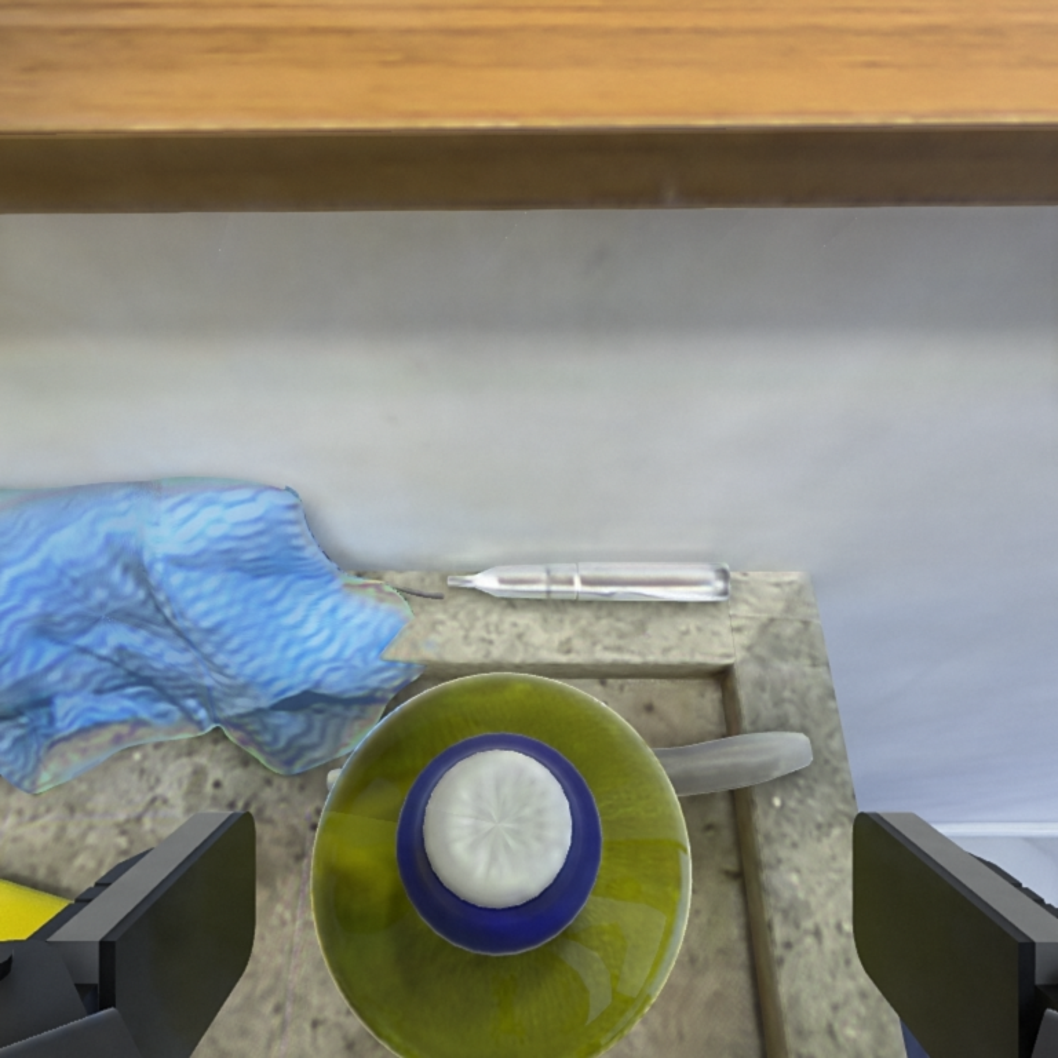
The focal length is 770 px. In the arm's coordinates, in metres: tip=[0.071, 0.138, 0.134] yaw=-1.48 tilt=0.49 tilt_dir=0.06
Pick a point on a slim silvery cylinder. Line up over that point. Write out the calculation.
Slim silvery cylinder: pixel (692, 575)
Where the gripper would land: (530, 907)
Gap right in the picture ≈ 0.063 m
Gap up in the picture ≈ 0.117 m
Picture right, in the arm's axes = (cos(yaw), sin(yaw)) = (cos(-1.48), sin(-1.48)) = (0.091, -0.996)
Picture up, in the arm's axes = (-sin(yaw), cos(yaw)) = (0.996, 0.091)
Move = gap right × picture right + gap up × picture up = 0.063 × (0.091, -0.996) + 0.117 × (0.996, 0.091) = (0.122, -0.052) m
Target = tip + move = (0.071, 0.138) + (0.122, -0.052) = (0.193, 0.086) m
Length of the move = √(0.122² + (-0.052)²) = 0.133 m
Lined up before the move (within 0.02 m)? 0.133 ≥ 0.02, so no
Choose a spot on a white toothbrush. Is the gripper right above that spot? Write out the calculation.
White toothbrush: pixel (732, 756)
Where the gripper would land: (530, 907)
Gap right in the picture ≈ 0.072 m
Gap up in the picture ≈ 0.049 m
Picture right, in the arm's axes = (cos(yaw), sin(yaw)) = (cos(-1.48), sin(-1.48)) = (0.091, -0.996)
Picture up, in the arm's axes = (-sin(yaw), cos(yaw)) = (0.996, 0.091)
Move = gap right × picture right + gap up × picture up = 0.072 × (0.091, -0.996) + 0.049 × (0.996, 0.091) = (0.055, -0.067) m
Target = tip + move = (0.071, 0.138) + (0.055, -0.067) = (0.126, 0.071) m
Length of the move = √(0.055² + (-0.067)²) = 0.087 m
Lined up (within 0.02 m)? 0.087 ≥ 0.02, so no
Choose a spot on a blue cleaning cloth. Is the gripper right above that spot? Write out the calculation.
Blue cleaning cloth: pixel (143, 616)
Where the gripper would land: (530, 907)
Gap right in the picture ≈ -0.138 m
Gap up in the picture ≈ 0.091 m
Picture right, in the arm's axes = (cos(yaw), sin(yaw)) = (cos(-1.48), sin(-1.48)) = (0.091, -0.996)
Picture up, in the arm's axes = (-sin(yaw), cos(yaw)) = (0.996, 0.091)
Move = gap right × picture right + gap up × picture up = -0.138 × (0.091, -0.996) + 0.091 × (0.996, 0.091) = (0.078, 0.146) m
Target = tip + move = (0.071, 0.138) + (0.078, 0.146) = (0.149, 0.284) m
Length of the move = √(0.078² + 0.146²) = 0.166 m
Lined up (within 0.02 m)? 0.166 ≥ 0.02, so no
